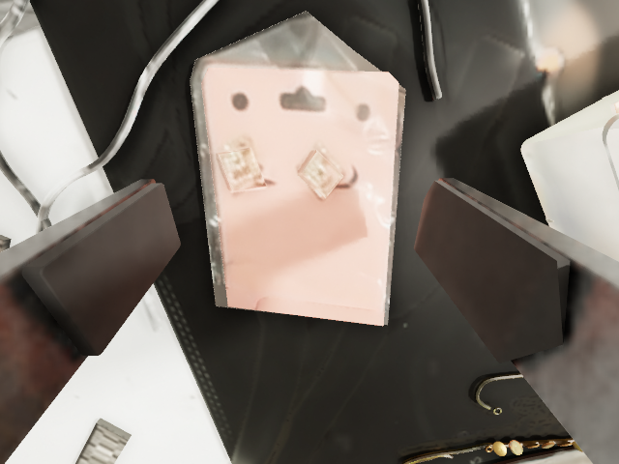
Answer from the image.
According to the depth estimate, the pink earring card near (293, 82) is 0.091 m from the camera.
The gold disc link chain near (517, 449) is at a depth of 0.131 m.
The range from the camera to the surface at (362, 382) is 0.123 m.
